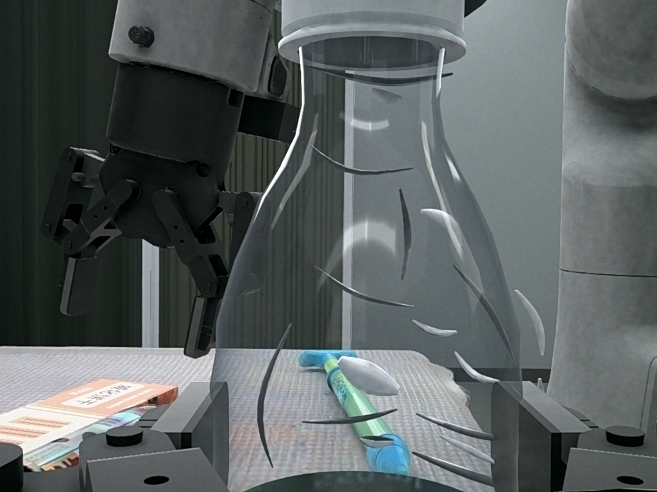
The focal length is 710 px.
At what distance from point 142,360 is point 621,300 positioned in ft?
2.06

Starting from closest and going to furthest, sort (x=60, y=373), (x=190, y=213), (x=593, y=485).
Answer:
(x=593, y=485) → (x=190, y=213) → (x=60, y=373)

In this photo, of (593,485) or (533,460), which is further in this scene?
(533,460)

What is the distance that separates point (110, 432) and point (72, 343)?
5.066 feet

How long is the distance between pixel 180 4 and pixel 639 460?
0.35 meters

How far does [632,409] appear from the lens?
0.51m

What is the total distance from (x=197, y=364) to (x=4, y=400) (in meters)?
0.25

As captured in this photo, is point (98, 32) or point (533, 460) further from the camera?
point (98, 32)

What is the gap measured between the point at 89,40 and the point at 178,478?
160.9cm

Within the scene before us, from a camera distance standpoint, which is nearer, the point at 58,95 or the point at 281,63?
the point at 281,63

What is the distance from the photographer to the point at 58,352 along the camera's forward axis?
0.98 metres

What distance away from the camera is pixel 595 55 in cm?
49.3

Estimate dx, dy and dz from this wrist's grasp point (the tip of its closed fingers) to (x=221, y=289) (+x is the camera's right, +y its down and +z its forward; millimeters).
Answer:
(-69, -12, 274)

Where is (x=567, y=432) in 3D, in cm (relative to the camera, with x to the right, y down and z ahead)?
(3.6, 2.8, 10.5)

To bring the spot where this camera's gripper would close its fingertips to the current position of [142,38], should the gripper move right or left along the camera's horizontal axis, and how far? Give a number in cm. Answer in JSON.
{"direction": "left", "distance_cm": 10.5}

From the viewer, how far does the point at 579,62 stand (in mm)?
538

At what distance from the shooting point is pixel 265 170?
171.2 cm

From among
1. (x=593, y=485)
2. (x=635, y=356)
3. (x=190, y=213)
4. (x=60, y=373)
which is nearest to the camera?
(x=593, y=485)

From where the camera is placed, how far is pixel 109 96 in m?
1.55

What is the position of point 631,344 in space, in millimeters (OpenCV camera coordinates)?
(221, 72, 518)

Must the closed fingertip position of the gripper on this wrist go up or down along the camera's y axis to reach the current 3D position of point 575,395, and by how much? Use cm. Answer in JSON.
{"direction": "down", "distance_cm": 7.8}

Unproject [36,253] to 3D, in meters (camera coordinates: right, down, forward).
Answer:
(-0.617, 0.016, 1.500)

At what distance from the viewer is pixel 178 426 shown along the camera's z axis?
0.11m

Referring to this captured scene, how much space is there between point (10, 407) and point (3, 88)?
0.97m

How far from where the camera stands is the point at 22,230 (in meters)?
1.49

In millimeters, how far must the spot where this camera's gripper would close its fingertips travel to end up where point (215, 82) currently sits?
297

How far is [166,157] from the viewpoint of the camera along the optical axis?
0.40 metres
